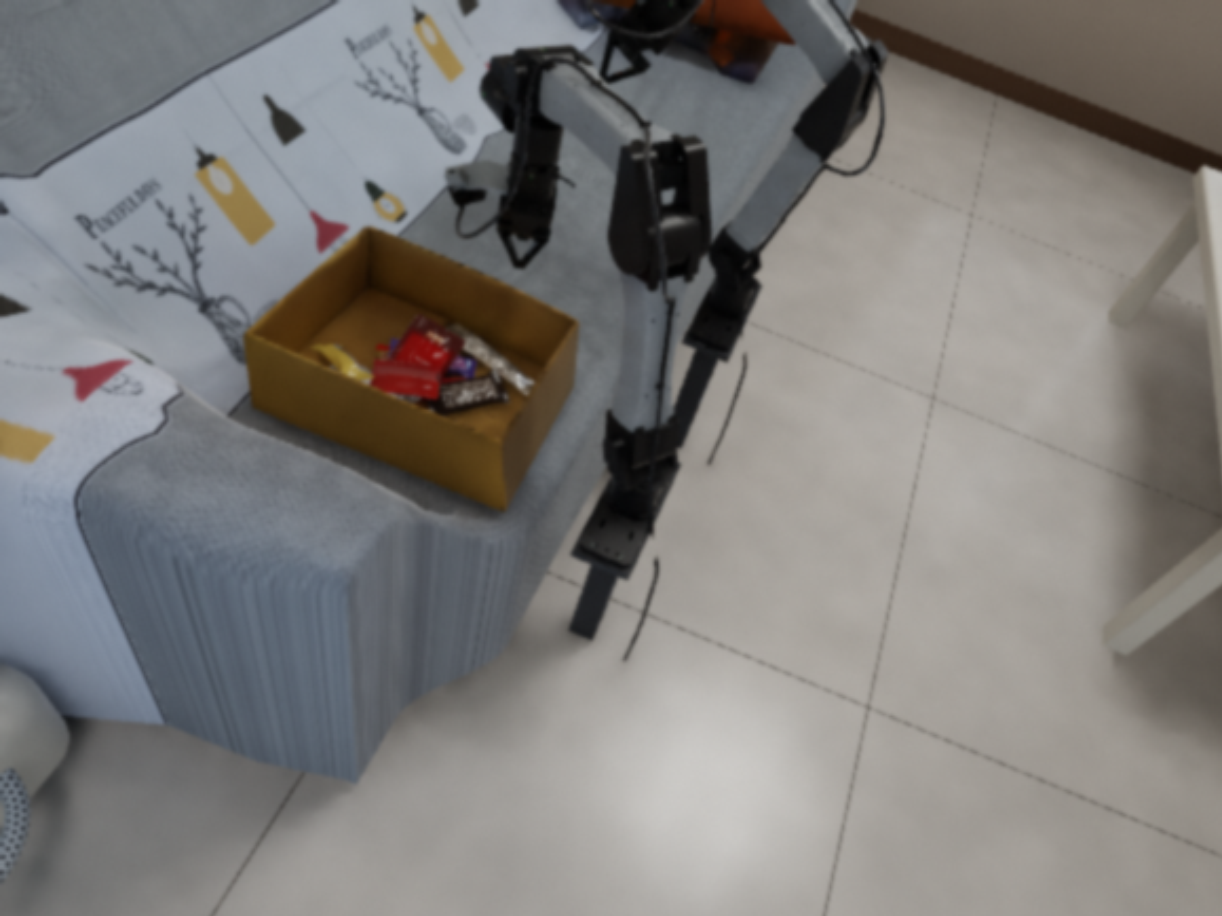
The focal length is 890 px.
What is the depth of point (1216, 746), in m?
1.593
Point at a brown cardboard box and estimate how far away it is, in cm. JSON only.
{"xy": [486, 450], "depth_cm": 103.0}
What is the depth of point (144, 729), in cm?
120.7
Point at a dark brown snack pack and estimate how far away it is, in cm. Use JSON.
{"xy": [492, 383], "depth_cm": 119.5}
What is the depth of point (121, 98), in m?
1.051
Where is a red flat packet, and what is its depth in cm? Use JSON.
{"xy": [408, 372], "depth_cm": 114.5}
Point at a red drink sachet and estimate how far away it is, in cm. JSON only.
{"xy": [423, 332], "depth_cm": 117.5}
